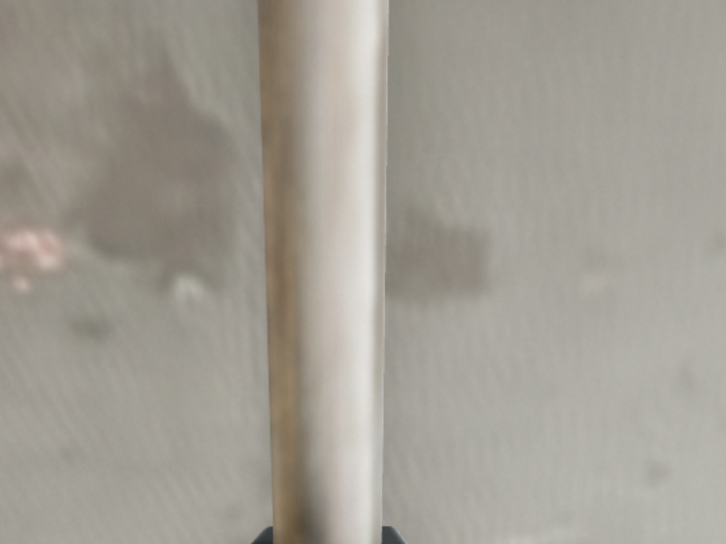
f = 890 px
Question: From where this photo was taken, how far away is the point at (350, 57)?
[A] 86 mm
[B] 154 mm
[C] 48 mm
Answer: A

Question: What is the distance between the camera and the point at (190, 466)?
[A] 91 mm
[B] 160 mm
[C] 281 mm
[D] 52 mm
Answer: B

Question: Find the distance between the point at (189, 4) and the camera.
[A] 99 mm
[B] 272 mm
[C] 139 mm
[D] 194 mm
Answer: C

